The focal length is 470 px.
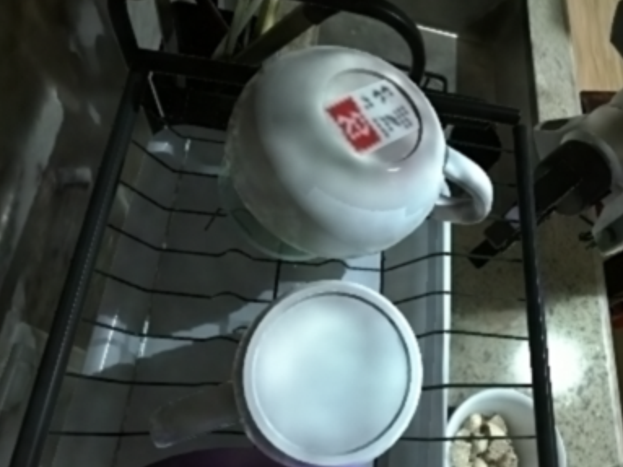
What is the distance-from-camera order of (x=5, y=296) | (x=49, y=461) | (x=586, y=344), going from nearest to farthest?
1. (x=5, y=296)
2. (x=49, y=461)
3. (x=586, y=344)

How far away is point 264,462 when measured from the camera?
0.219 m

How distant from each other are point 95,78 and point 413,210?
0.253m

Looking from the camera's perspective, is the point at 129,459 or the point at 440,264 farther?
the point at 440,264

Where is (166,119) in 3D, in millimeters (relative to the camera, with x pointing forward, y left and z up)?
(354, 92, 76)

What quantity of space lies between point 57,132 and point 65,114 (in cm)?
1.4

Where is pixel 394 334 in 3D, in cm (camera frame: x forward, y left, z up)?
(18.8, -3.6, -4.2)

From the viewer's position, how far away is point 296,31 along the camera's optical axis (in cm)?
28.7

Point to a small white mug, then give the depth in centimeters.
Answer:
(287, 389), 17.9 centimeters

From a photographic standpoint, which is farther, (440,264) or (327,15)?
(440,264)

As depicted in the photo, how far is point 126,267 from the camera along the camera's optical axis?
0.300 meters

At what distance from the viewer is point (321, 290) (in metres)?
0.190

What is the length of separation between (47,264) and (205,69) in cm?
15.6

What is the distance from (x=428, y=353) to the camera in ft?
0.963

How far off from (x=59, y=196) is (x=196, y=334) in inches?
4.76

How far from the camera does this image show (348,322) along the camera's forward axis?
0.188 metres

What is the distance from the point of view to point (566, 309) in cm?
60.5

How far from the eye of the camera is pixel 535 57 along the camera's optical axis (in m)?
0.803
